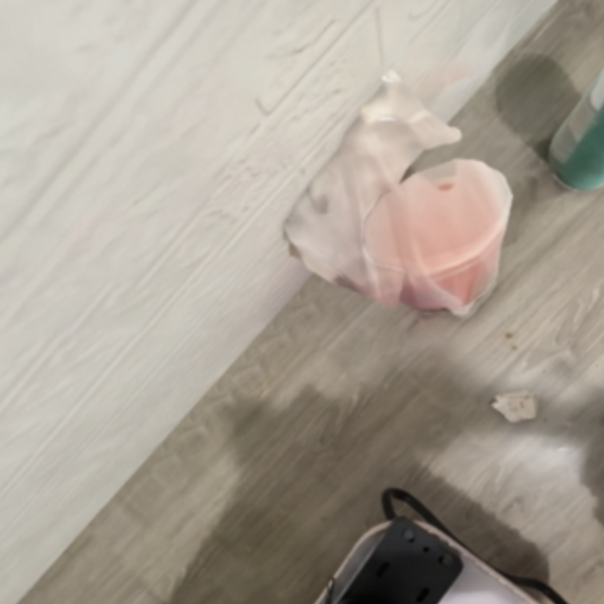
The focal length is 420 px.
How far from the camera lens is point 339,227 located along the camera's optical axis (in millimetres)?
418

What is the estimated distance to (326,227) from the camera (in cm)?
42.3

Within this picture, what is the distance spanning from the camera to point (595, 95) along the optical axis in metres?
0.405

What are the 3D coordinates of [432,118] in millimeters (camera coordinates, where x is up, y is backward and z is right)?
(160, -383, 131)

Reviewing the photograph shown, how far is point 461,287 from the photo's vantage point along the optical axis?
47.7 centimetres

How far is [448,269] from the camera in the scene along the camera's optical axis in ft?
1.379

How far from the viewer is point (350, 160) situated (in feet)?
1.325

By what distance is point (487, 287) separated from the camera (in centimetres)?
51.4

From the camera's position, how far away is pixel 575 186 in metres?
0.522

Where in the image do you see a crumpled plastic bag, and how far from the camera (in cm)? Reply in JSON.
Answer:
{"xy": [388, 243], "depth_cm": 40.7}
